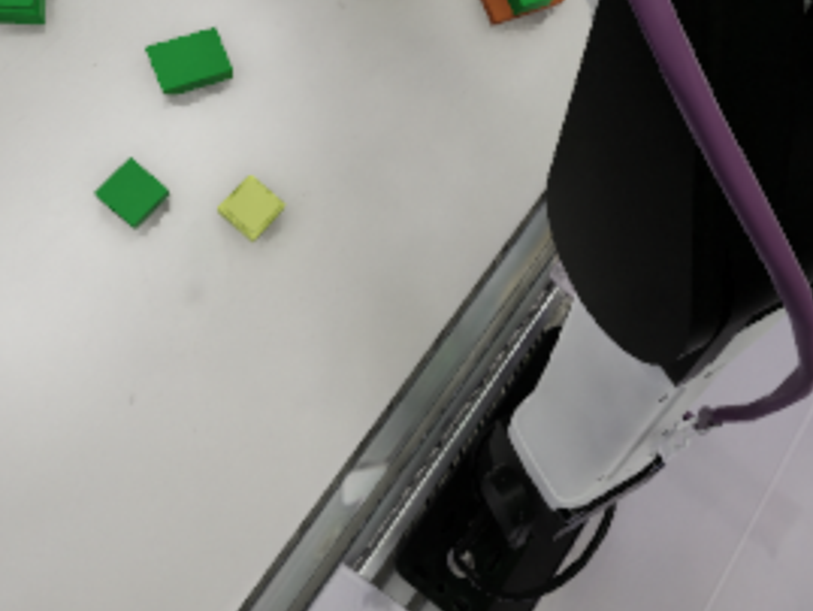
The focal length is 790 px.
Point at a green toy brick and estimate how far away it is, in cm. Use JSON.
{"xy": [182, 55], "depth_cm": 52.1}
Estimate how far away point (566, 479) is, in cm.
37.5
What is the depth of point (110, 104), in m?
0.53
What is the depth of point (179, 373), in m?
0.51
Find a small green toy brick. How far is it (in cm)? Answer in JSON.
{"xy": [134, 189], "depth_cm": 49.8}
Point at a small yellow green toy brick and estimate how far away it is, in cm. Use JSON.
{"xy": [252, 213], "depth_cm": 51.5}
